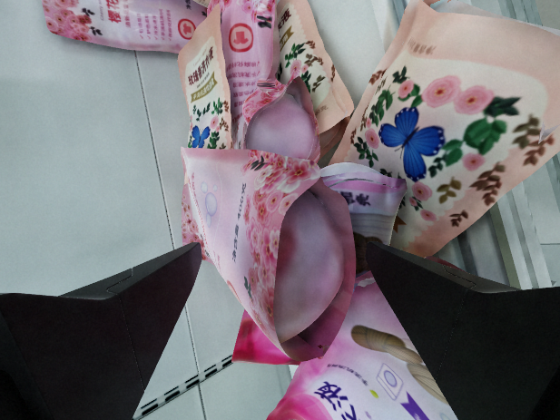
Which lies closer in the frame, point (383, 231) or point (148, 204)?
point (383, 231)

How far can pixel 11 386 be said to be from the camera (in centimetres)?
3.7

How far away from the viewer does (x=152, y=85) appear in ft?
1.025

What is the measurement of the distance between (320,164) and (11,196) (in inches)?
12.91

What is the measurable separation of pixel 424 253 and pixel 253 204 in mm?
123

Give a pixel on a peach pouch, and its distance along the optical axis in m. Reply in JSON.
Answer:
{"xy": [200, 68], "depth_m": 0.229}

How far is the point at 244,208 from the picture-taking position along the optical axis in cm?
11.2

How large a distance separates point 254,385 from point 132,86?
0.484 metres

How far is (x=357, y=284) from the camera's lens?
12.9 cm

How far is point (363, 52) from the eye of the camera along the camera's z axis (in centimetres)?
16.0

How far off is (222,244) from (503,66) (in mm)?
155

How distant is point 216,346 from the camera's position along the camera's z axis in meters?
0.301

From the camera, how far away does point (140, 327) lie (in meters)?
0.063

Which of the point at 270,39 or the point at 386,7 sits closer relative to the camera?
the point at 386,7

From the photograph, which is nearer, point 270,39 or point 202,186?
point 202,186

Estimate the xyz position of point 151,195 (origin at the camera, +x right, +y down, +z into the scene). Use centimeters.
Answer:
(-17.9, -2.0, 28.7)

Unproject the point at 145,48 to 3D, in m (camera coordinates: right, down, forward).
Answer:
(-0.195, -0.234, 0.301)

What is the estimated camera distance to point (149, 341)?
67 millimetres

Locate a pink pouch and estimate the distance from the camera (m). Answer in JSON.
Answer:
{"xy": [291, 280], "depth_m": 0.089}
